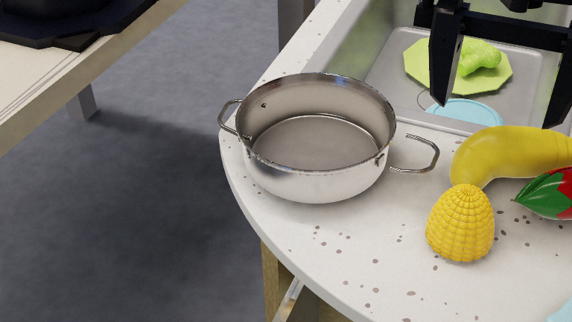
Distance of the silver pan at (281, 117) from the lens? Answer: 44.8 centimeters
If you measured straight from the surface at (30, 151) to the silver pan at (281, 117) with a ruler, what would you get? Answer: 91.3 centimeters
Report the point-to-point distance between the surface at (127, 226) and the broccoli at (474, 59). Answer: 67.9 centimeters
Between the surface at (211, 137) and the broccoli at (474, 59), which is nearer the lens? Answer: the broccoli at (474, 59)
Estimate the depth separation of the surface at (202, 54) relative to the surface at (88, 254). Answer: 43.6 centimeters
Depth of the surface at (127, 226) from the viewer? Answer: 107.6 centimeters
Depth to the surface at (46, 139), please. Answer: 125.1 centimeters
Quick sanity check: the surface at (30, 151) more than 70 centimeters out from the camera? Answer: yes
